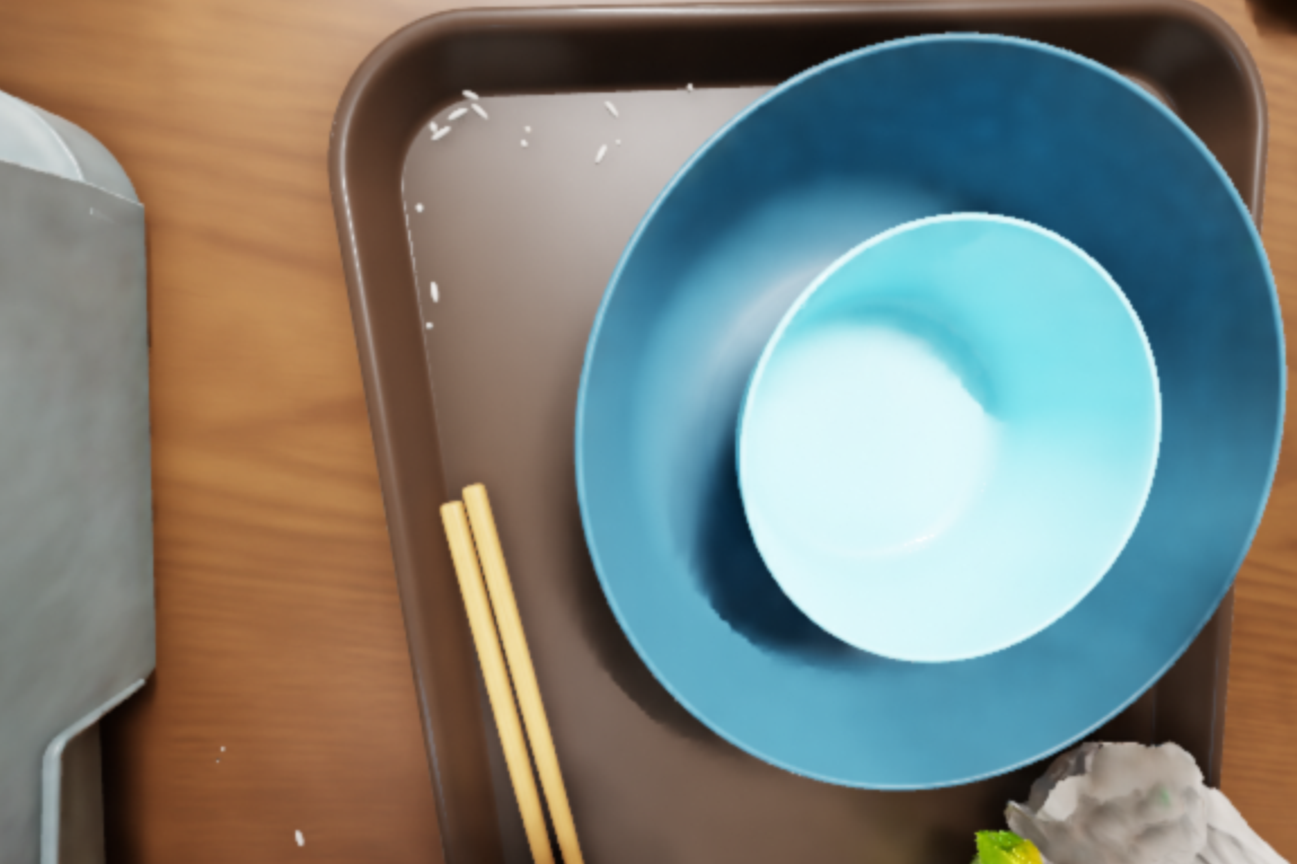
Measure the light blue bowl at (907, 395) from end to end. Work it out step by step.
True size ≈ 12.0 cm
Edge pixels: (789, 598), (1110, 277)
Size in pixels = √((1110 − 789)² + (598 − 277)²) = 454 px
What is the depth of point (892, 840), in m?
0.213
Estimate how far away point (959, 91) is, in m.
0.139
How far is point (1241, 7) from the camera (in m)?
0.186
